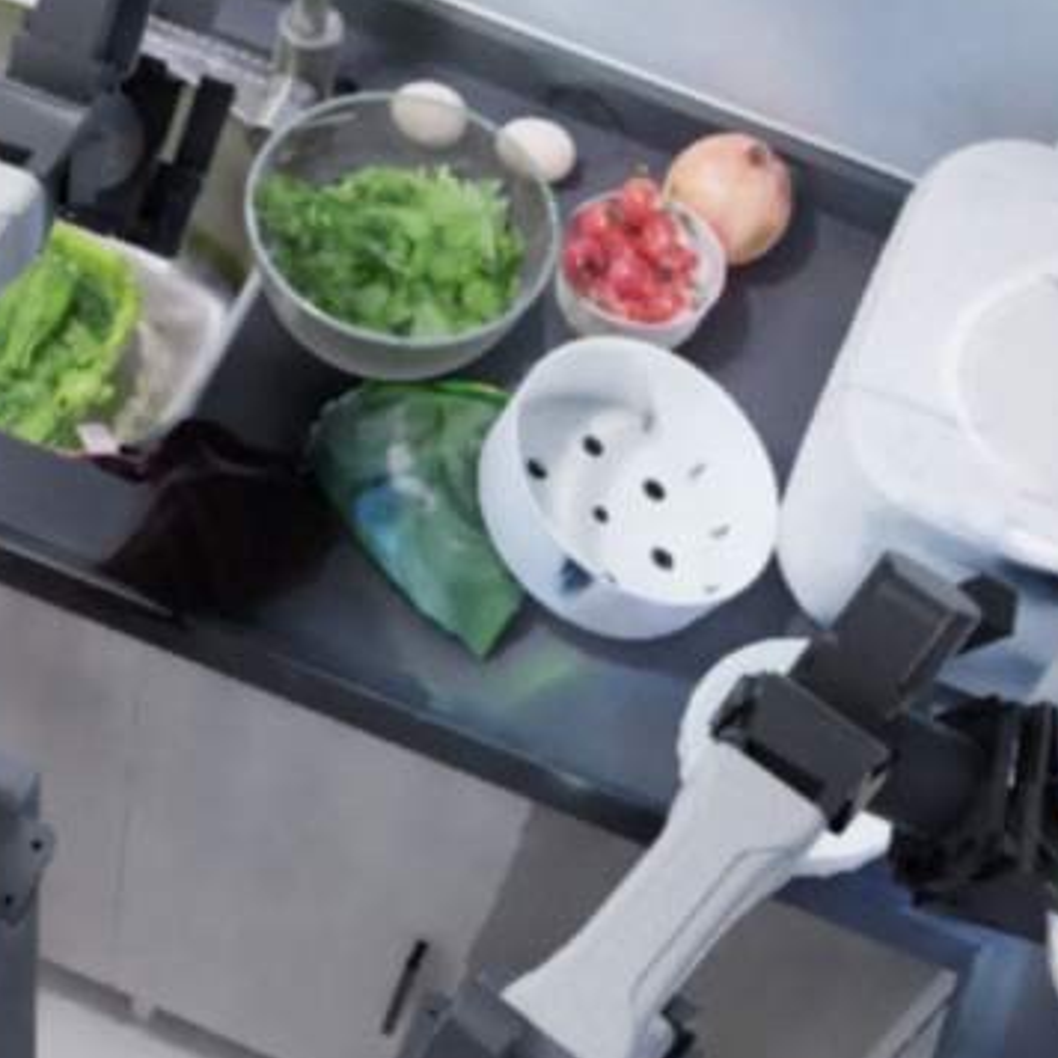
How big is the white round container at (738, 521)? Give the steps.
Actual size ≈ 19.3 cm
Edge pixels: (520, 385), (732, 596)
Size in pixels = √((732 - 520)² + (596 - 385)²) = 299 px
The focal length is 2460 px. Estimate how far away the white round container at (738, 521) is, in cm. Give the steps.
Depth = focal length · actual size / size in pixels = 2460 · 19.3 / 299 = 158.8 cm
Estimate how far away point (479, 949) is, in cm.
184.1
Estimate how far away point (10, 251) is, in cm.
117.2
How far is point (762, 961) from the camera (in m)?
1.675
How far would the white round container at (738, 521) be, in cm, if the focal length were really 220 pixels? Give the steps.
Depth = focal length · actual size / size in pixels = 220 · 19.3 / 299 = 14.2 cm
